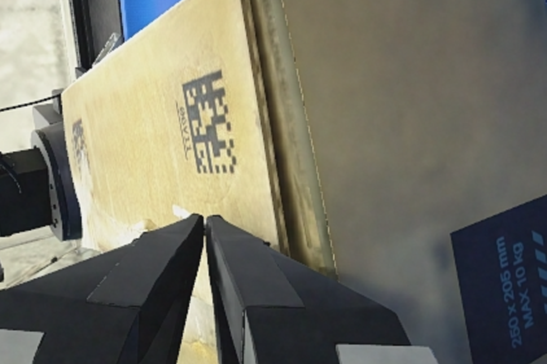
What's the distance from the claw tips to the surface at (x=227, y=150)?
2.1 cm.
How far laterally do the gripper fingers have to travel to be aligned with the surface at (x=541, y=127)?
Right 11.0 cm.
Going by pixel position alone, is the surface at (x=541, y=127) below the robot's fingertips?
No.
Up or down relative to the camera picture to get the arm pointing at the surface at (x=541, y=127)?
Up.
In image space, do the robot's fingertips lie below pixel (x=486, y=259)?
No.
